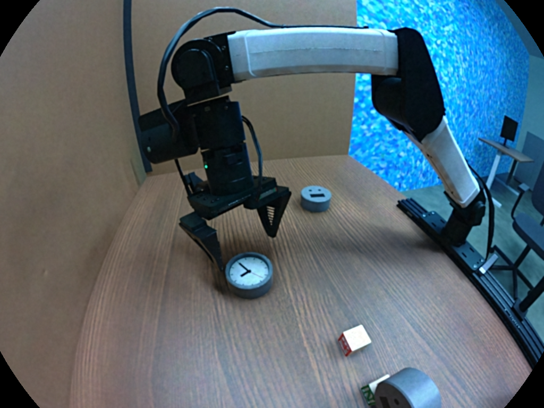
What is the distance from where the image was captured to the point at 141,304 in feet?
0.940

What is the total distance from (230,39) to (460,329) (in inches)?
20.37

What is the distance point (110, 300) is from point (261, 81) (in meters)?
0.722

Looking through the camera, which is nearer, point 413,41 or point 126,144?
point 413,41

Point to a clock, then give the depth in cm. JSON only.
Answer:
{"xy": [253, 276], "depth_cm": 32.0}

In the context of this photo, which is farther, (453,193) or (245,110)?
(245,110)

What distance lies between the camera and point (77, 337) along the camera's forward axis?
199 mm

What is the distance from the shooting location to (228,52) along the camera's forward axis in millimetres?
168

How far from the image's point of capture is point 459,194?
265 millimetres

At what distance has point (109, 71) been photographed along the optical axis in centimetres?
38.7

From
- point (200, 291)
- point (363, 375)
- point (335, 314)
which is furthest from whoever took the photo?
point (200, 291)

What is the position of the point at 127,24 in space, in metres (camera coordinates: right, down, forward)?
(-0.463, -0.576, 0.395)

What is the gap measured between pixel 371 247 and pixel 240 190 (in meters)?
0.303

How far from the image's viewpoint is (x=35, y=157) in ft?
0.575

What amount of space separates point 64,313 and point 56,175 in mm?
232

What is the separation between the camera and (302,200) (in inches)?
20.24

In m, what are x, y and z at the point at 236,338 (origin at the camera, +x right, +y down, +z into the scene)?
(-0.050, 0.189, 0.255)

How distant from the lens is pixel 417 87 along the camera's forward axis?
0.552ft
